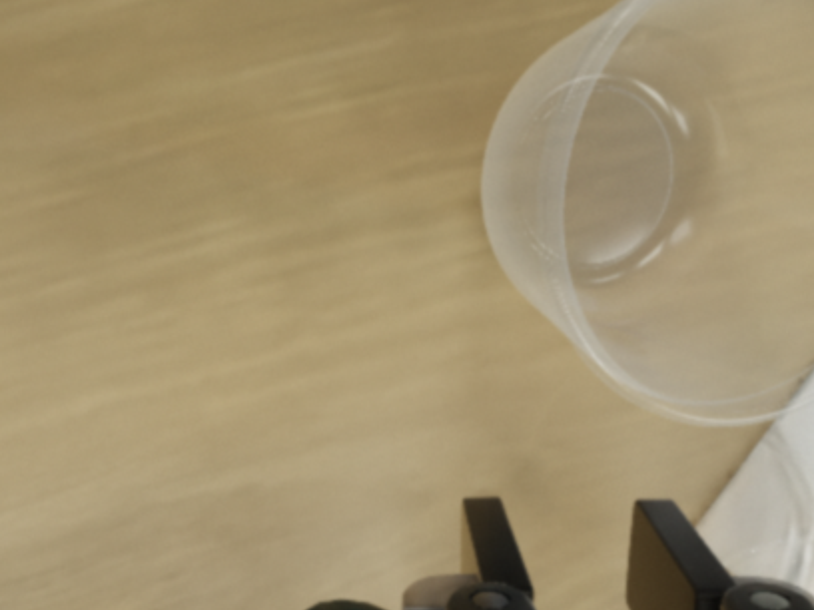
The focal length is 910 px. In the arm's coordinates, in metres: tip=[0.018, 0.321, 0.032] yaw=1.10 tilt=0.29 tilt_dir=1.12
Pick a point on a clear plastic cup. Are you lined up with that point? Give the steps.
Clear plastic cup: pixel (773, 124)
Going straight down, the gripper lands at: (425, 419)
Error right in the picture ≈ 0.080 m
Error up in the picture ≈ 0.074 m
Picture right, in the arm's axes = (cos(yaw), sin(yaw)) = (cos(1.10), sin(1.10)) = (0.454, 0.891)
Picture up, in the arm's axes = (-sin(yaw), cos(yaw)) = (-0.891, 0.454)
Move = error right * picture right + error up * picture up = 0.080 * (0.454, 0.891) + 0.074 * (-0.891, 0.454) = (-0.030, 0.105) m
New position = tip + move = (0.018, 0.321) + (-0.030, 0.105) = (-0.012, 0.426) m
Length of the move = sqrt((-0.030)^2 + 0.105^2) = 0.109 m
Lined up (within 0.02 m)? 0.109 >= 0.02, so no
